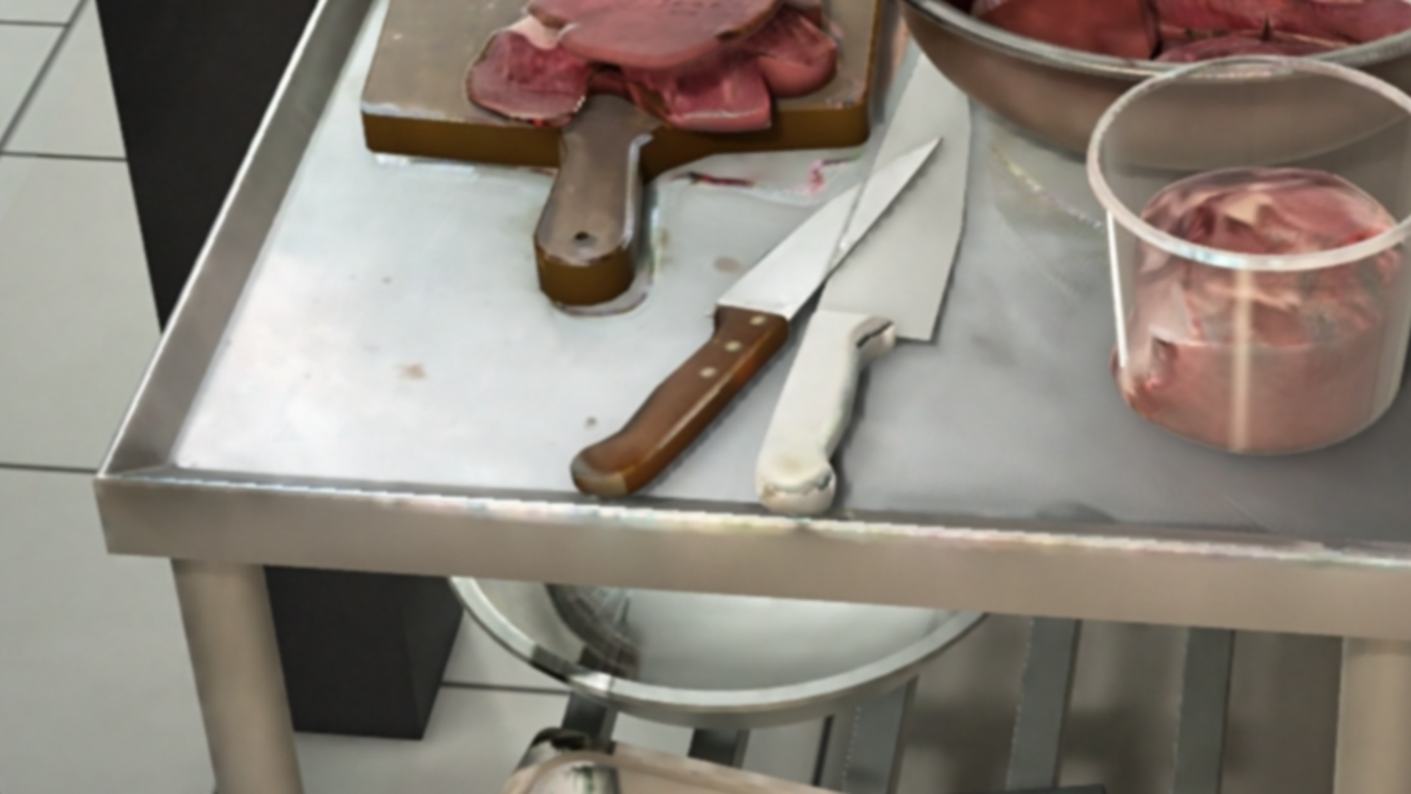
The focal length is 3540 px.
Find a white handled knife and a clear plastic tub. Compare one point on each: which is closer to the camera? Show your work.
White handled knife: pixel (924, 236), depth ≈ 158.0 cm
Clear plastic tub: pixel (1231, 299), depth ≈ 140.2 cm
Depths: 140.2 < 158.0
Closer to the camera: clear plastic tub
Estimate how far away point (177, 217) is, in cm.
233.1
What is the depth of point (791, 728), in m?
2.593
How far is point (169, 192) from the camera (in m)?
2.320
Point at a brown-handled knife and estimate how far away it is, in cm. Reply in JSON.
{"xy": [751, 344], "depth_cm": 150.2}
